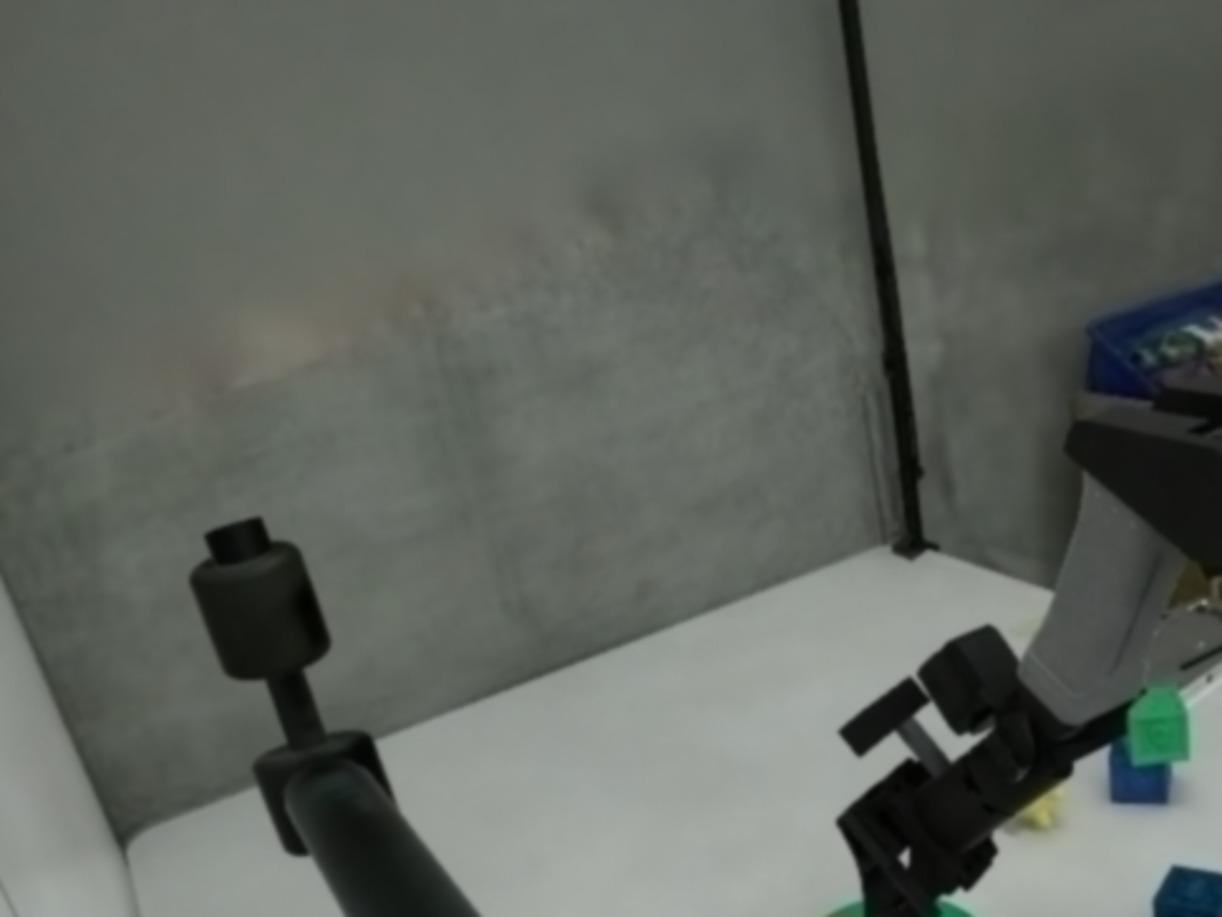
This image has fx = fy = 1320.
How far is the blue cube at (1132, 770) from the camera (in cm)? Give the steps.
Real size ~ 5.7 cm
Opposite edges: (1109, 770), (1170, 770)
Apparent size = 1170 - 1109 = 61 px
Depth = focal length * real size / apparent size = 1320 * 5.7 / 61 = 123.3 cm
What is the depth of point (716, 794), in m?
1.47
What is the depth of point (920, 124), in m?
2.04
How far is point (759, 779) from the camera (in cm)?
148.5
